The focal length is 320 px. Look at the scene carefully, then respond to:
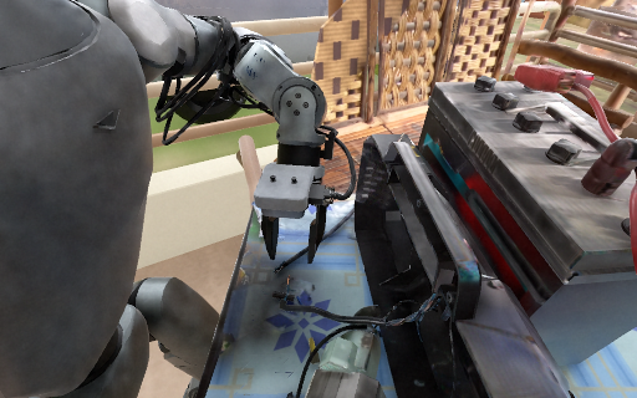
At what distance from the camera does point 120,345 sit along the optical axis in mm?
380

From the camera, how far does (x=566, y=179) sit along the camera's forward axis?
0.25 m

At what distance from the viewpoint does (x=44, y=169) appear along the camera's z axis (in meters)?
0.15

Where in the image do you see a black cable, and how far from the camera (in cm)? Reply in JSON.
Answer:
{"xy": [339, 317], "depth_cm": 31.5}

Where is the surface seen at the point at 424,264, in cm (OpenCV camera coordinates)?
(8.2, 5.0, 24.9)

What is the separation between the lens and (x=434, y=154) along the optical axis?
0.39m

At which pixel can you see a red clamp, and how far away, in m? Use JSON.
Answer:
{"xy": [535, 77], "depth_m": 0.323}

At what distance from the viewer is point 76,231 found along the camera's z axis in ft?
0.60

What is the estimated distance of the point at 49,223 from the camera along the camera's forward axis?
0.536 ft

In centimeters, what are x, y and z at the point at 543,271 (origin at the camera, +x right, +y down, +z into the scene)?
(16.4, 5.3, 23.5)

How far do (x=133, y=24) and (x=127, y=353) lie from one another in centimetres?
35.7

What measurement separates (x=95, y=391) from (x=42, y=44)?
347 millimetres

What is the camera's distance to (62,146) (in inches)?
6.52

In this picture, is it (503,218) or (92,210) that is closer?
(92,210)

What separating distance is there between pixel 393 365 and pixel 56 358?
0.30 meters

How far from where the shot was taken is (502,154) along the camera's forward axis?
0.888 ft

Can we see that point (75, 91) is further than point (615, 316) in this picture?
No

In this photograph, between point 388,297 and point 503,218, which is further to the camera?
point 388,297

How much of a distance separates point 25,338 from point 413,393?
0.32m
